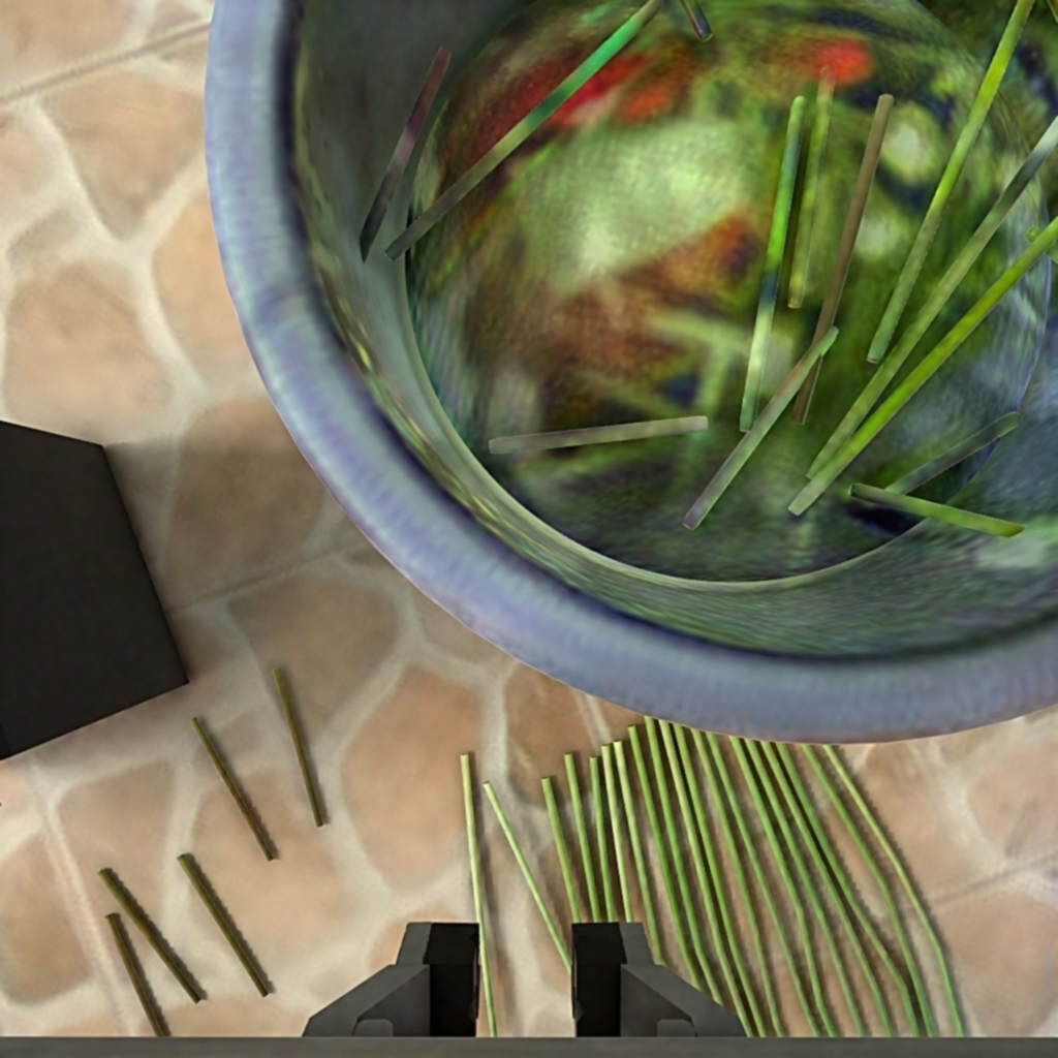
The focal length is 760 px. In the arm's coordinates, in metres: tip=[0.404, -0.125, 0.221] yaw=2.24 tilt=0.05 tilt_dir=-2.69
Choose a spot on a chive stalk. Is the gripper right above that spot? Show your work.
Chive stalk: at (817, 1034)
Going straight down, the gripper lands at: (522, 698)
Offset right in the picture ≈ 0.161 m
Offset up in the picture ≈ -0.182 m
Picture right, in the arm's axes = (cos(yaw), sin(yaw)) = (cos(2.24), sin(2.24)) = (-0.620, 0.784)
Picture up, in the arm's axes = (-sin(yaw), cos(yaw)) = (-0.784, -0.620)
Move = offset right × picture right + offset up × picture up = 0.161 × (-0.620, 0.784) + (-0.182) × (-0.784, -0.620) = (0.043, 0.239) m
New position = tip + move = (0.404, -0.125) + (0.043, 0.239) = (0.447, 0.114) m
Distance to move = √(0.043² + 0.239²) = 0.243 m
Lined up (within 0.02 m)? 0.243 ≥ 0.02, so no
